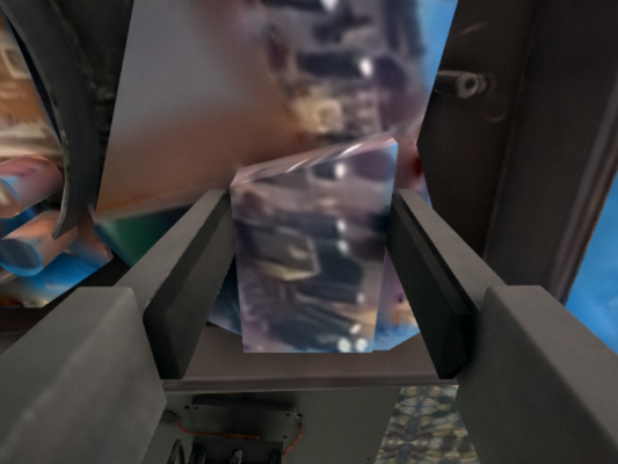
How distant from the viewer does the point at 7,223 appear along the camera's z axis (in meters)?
0.12

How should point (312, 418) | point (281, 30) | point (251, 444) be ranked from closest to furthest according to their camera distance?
point (281, 30)
point (251, 444)
point (312, 418)

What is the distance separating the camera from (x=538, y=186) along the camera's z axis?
4.17 inches

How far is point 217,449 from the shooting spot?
1.698ft

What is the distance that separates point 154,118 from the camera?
79mm

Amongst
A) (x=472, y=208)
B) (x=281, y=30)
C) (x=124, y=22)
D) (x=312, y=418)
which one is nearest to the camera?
(x=281, y=30)

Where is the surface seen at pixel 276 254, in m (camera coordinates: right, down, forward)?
(-0.008, 0.006, 0.081)

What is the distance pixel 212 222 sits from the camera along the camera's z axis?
67 millimetres

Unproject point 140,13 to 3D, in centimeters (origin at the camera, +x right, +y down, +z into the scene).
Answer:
(-3.5, -4.6, 7.0)

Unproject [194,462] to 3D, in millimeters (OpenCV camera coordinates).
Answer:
(-170, 342, 494)

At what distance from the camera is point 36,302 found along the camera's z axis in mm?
137

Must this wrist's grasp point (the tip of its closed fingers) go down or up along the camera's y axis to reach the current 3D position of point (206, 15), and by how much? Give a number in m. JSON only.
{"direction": "up", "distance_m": 0.041}

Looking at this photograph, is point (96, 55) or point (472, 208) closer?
point (96, 55)

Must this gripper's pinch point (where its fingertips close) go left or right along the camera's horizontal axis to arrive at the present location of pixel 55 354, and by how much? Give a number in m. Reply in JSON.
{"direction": "left", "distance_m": 0.024}

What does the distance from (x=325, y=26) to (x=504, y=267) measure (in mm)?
105

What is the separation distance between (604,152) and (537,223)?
0.03 metres

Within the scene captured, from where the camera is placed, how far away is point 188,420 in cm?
57.3

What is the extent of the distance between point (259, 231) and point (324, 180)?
0.02m

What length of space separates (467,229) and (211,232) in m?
0.10

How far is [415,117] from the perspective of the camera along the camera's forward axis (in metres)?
0.08

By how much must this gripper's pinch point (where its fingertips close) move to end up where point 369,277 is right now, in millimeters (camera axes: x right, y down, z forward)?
(15, 16, -1)

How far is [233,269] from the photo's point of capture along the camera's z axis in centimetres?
9.8

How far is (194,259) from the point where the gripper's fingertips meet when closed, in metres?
0.04

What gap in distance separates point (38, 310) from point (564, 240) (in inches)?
7.94

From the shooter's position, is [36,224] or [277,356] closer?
[36,224]

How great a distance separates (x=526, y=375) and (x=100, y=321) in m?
0.04

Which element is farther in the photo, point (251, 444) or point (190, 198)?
point (251, 444)
